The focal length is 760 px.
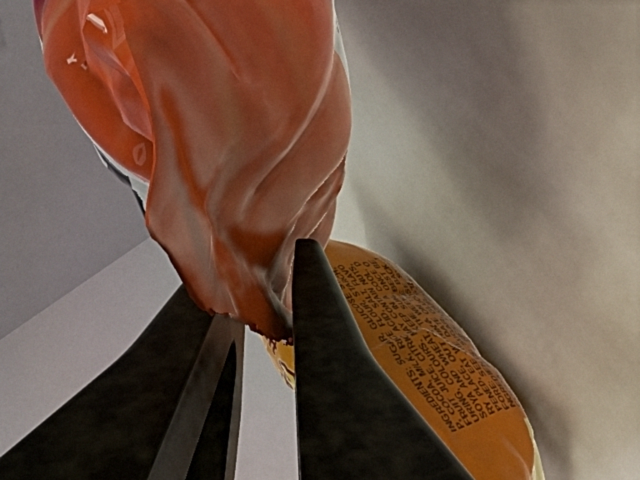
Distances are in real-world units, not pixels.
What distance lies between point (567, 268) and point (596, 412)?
0.226 ft

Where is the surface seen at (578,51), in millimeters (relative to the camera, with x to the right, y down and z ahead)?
(43, -31, 126)

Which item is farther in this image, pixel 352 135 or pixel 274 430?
pixel 274 430

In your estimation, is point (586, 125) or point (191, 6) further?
point (586, 125)

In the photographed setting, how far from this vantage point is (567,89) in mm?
136

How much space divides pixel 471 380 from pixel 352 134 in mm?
102

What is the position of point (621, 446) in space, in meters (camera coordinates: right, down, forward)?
(0.091, 0.062, 0.229)

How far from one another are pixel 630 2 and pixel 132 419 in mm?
88

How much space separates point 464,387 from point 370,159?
91mm

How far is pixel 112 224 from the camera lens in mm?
670

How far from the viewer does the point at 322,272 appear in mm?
95

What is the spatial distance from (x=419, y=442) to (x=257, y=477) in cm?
59.9

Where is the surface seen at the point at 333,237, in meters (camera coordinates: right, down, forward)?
(0.009, -0.001, 0.488)

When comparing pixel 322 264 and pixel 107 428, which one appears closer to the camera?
pixel 107 428

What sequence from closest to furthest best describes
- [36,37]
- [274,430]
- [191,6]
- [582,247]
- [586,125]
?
[191,6], [586,125], [582,247], [36,37], [274,430]

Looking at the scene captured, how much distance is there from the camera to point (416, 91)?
0.664 feet

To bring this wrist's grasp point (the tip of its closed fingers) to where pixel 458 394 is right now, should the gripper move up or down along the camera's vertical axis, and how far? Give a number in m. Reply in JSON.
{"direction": "down", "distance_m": 0.052}

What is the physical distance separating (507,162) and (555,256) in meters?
0.03

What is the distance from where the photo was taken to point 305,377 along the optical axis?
0.07 meters

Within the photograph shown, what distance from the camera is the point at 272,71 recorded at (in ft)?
0.25

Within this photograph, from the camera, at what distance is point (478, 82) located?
0.544 feet

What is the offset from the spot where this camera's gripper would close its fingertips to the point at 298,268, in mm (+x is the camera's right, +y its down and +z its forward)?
(5, -1, -16)

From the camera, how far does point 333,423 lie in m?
0.06

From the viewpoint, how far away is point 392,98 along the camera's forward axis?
0.22 m

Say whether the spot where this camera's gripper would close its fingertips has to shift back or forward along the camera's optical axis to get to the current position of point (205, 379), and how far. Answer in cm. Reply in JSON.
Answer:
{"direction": "back", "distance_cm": 3.2}

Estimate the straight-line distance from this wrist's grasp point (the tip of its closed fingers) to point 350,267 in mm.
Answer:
202

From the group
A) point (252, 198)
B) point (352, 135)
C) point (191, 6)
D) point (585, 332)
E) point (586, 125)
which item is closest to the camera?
point (191, 6)
